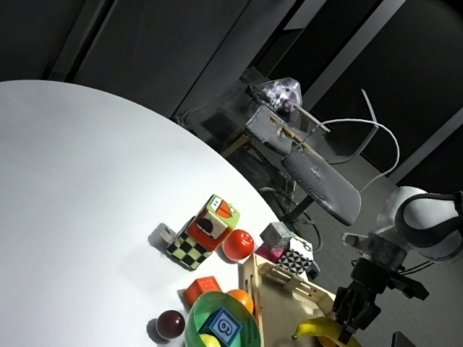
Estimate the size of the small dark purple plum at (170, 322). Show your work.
Physical size ≈ 5.0 cm
Edges: (170, 310), (170, 339)
Size in the image = 339 - 310 = 29 px
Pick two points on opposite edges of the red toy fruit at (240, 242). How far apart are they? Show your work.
Physical size ≈ 7.8 cm
Edges: (227, 256), (249, 234)
Size in the image = √((249 - 227)² + (256 - 234)²) = 31 px
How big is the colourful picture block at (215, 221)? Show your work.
Physical size ≈ 10.6 cm
Edges: (199, 242), (229, 204)
Size in the image = √((229 - 199)² + (242 - 204)²) = 48 px
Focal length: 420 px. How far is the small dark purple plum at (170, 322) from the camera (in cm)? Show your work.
Depth = focal length × physical size / size in the image = 420 × 5.0 / 29 = 72.4 cm
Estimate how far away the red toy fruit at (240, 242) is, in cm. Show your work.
Depth = focal length × physical size / size in the image = 420 × 7.8 / 31 = 105.7 cm
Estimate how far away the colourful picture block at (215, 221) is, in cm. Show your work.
Depth = focal length × physical size / size in the image = 420 × 10.6 / 48 = 92.8 cm
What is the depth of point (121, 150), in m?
1.132
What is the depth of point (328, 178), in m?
2.354
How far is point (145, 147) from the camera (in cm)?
121.1
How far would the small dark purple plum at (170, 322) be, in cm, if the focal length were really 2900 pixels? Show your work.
Depth = focal length × physical size / size in the image = 2900 × 5.0 / 29 = 500.0 cm
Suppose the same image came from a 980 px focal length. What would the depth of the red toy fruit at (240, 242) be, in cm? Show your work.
Depth = focal length × physical size / size in the image = 980 × 7.8 / 31 = 246.6 cm
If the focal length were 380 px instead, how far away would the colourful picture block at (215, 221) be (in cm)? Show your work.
Depth = focal length × physical size / size in the image = 380 × 10.6 / 48 = 83.9 cm
